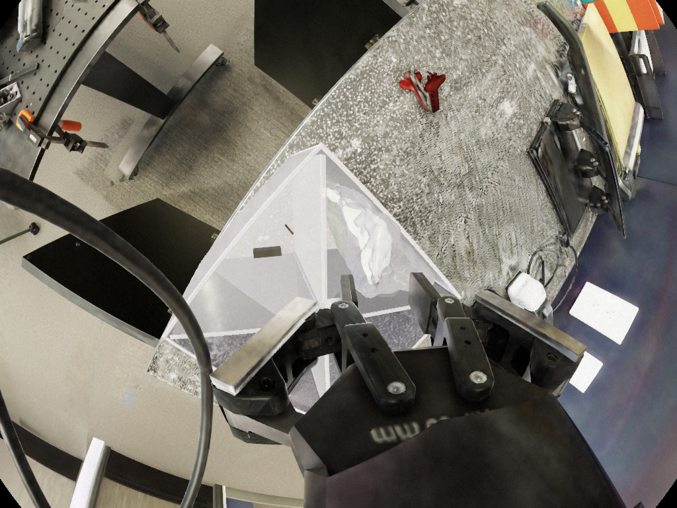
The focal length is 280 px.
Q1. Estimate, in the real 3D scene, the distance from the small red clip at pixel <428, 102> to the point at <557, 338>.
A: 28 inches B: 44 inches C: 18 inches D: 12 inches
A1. D

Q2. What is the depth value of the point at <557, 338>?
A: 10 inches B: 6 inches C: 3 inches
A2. C

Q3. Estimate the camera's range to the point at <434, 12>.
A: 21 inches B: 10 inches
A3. B

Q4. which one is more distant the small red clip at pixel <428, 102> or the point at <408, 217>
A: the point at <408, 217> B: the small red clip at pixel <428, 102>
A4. A

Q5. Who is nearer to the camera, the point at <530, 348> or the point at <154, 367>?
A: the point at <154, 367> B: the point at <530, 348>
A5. B

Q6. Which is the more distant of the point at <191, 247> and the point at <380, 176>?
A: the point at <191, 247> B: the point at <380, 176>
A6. A

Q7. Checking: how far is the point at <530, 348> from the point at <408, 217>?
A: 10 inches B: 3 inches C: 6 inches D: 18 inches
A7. A

